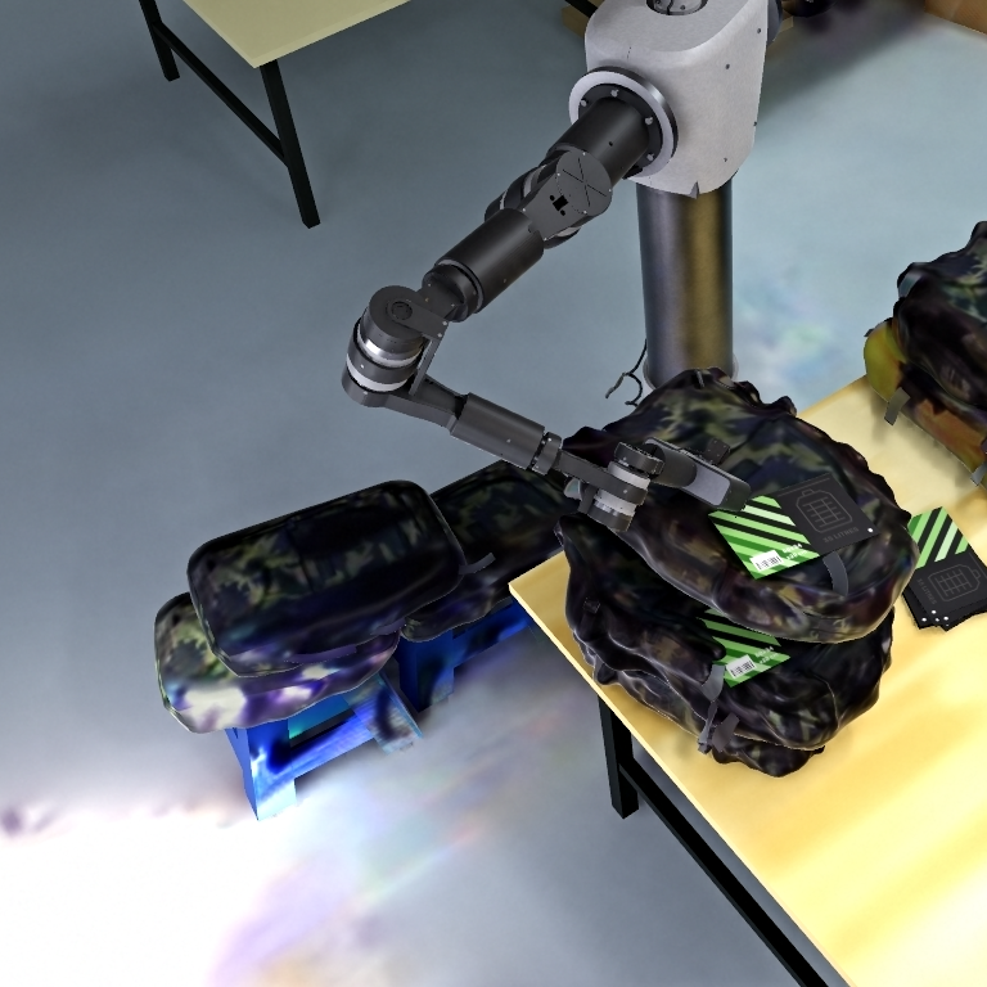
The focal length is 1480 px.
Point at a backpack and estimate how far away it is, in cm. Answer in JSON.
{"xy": [363, 589], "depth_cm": 286.0}
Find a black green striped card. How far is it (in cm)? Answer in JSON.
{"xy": [758, 539], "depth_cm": 202.1}
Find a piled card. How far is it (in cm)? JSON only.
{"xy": [952, 568], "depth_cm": 246.8}
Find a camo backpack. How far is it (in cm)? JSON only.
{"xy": [982, 435], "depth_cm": 253.1}
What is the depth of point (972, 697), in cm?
232.4
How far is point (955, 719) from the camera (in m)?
2.299
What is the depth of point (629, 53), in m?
2.109
